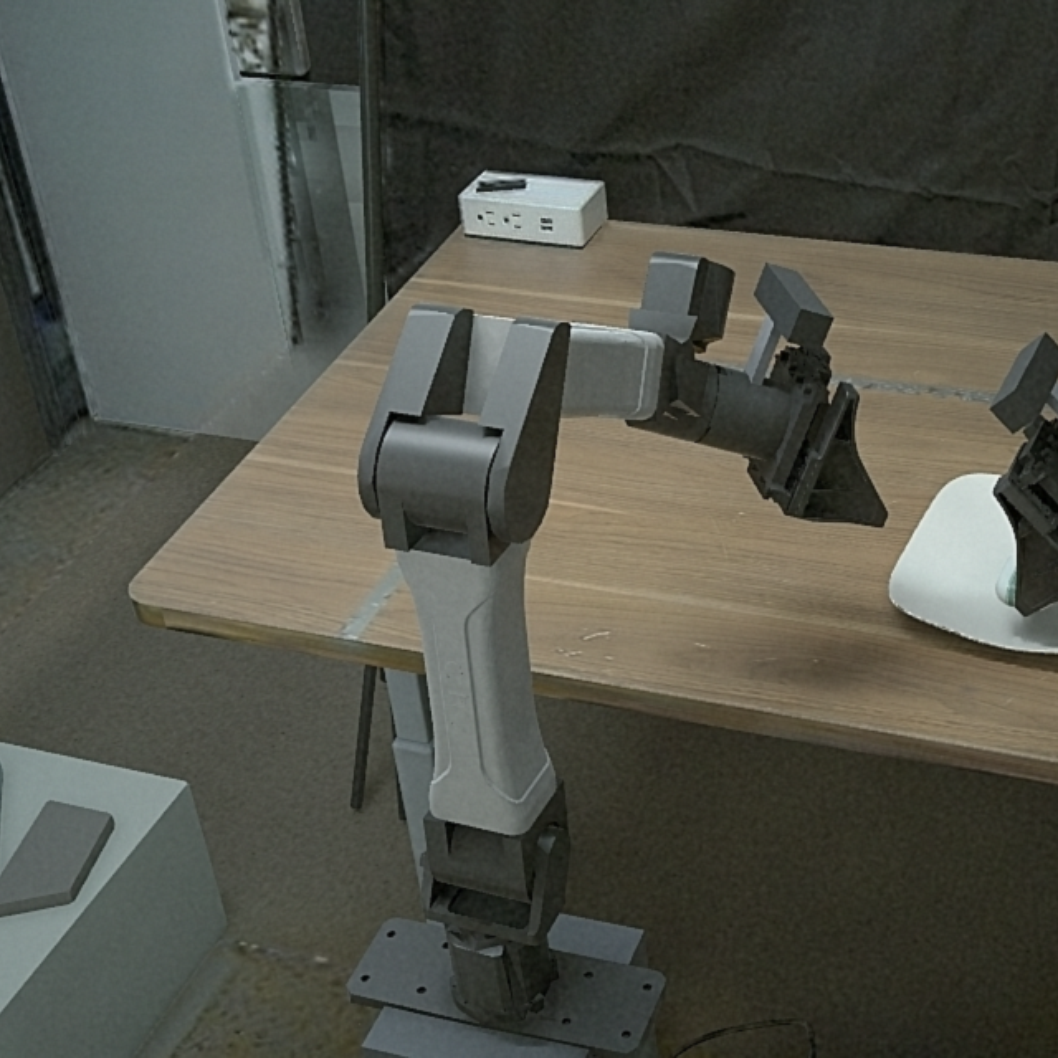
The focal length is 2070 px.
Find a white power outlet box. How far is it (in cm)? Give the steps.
Location: (536, 210)
Edge pixels: (458, 202), (608, 217)
Apparent size = sqrt((608 - 458)^2 + (217 - 202)^2) = 151 px
Real size: about 16.0 cm
Distance = focal length * real size / apparent size = 2070 * 16.0 / 151 = 219.3 cm
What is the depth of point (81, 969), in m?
2.32
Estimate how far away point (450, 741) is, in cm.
121.2
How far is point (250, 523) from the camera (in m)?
1.79
